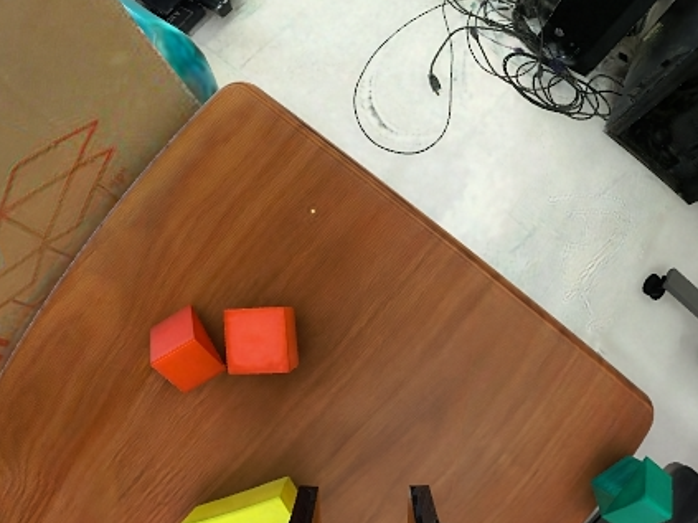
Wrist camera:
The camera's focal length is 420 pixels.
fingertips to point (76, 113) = 0.230 m.
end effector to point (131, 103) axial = 0.066 m.
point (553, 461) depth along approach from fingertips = 0.064 m.
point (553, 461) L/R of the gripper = Right.
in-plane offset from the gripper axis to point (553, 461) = Right 0.105 m and down 0.025 m.
